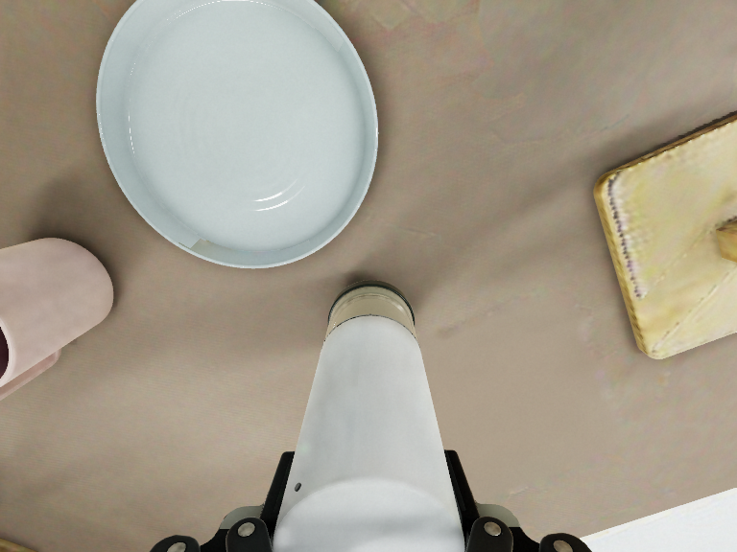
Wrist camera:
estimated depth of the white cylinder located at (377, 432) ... 12.9 centimetres.
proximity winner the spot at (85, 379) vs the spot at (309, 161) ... The spot at (309, 161).
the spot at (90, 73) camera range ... 25.9 centimetres.
